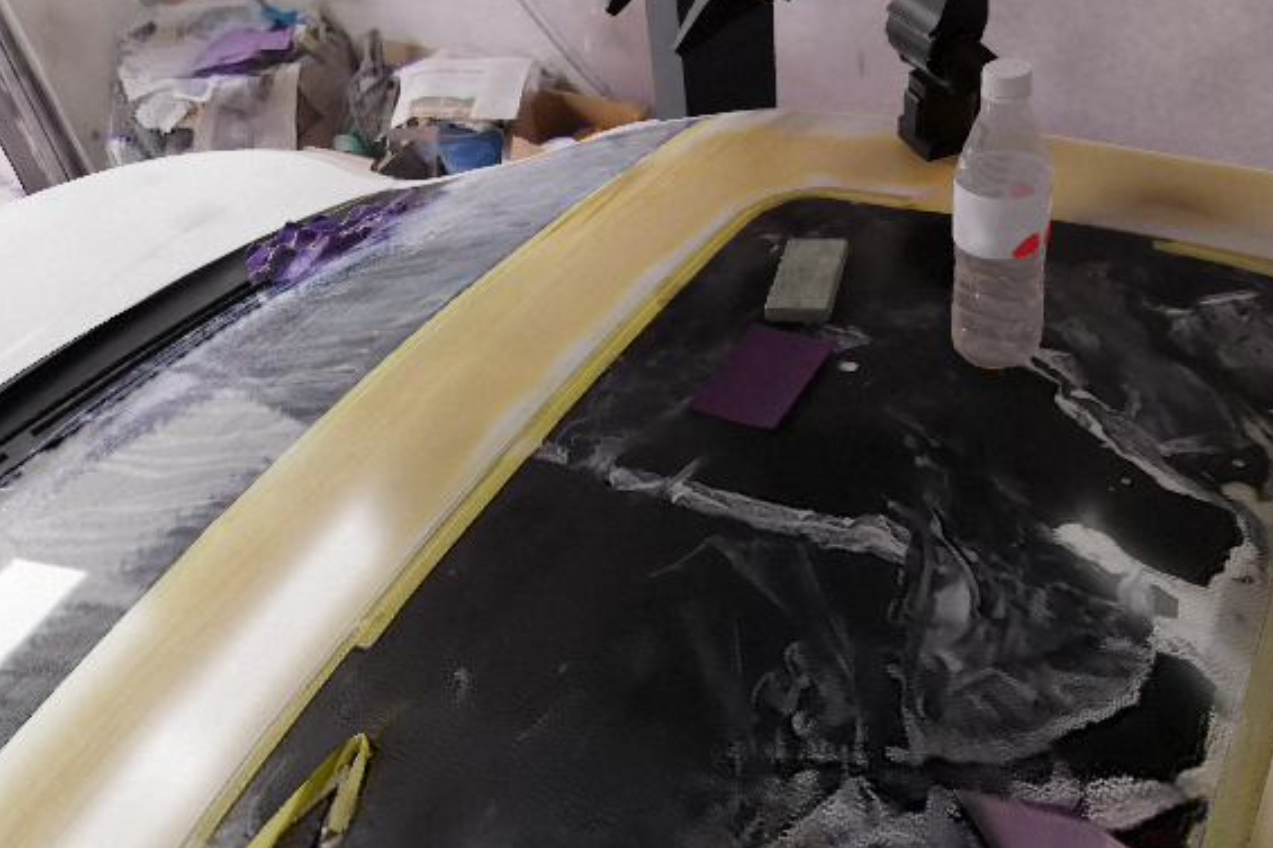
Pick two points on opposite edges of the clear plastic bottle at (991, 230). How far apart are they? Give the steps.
Physical span ≈ 6.3 cm
Endpoints: (953, 230), (1049, 232)
Apparent span = √((1049 - 953)² + (232 - 230)²) = 96 px
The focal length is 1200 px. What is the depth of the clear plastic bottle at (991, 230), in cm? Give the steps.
Depth = focal length × physical span / apparent span = 1200 × 6.3 / 96 = 78.8 cm
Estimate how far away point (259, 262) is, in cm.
182.1
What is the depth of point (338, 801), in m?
0.693
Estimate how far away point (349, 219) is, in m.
1.820
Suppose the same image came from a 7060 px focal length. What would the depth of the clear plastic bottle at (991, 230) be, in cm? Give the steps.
Depth = focal length × physical span / apparent span = 7060 × 6.3 / 96 = 463.3 cm
